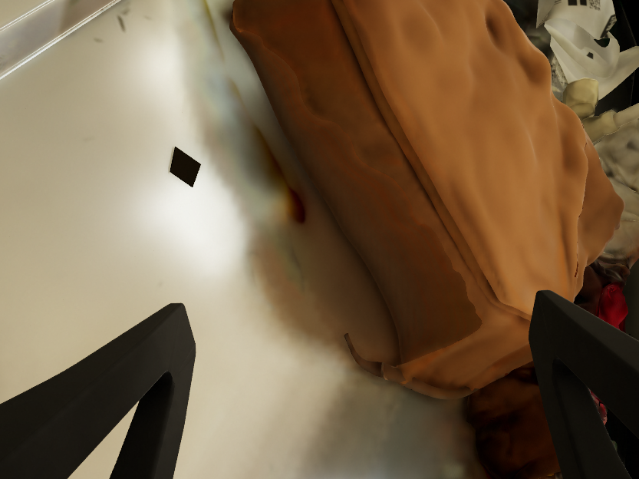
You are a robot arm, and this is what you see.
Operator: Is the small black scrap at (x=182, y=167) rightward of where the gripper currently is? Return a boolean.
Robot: false
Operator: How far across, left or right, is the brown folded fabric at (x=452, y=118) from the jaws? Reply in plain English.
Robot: 6.2 centimetres to the right to line up with the brown folded fabric at (x=452, y=118).
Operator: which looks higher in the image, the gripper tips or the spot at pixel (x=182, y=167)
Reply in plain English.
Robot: In the image, the spot at pixel (x=182, y=167) appears higher than the gripper tips.
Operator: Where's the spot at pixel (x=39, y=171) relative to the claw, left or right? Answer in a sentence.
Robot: The answer is left.
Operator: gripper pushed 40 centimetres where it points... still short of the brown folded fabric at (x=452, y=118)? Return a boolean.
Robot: false
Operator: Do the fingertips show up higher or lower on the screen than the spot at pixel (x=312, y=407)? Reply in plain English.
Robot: In the picture, the fingertips appear higher than the spot at pixel (x=312, y=407).
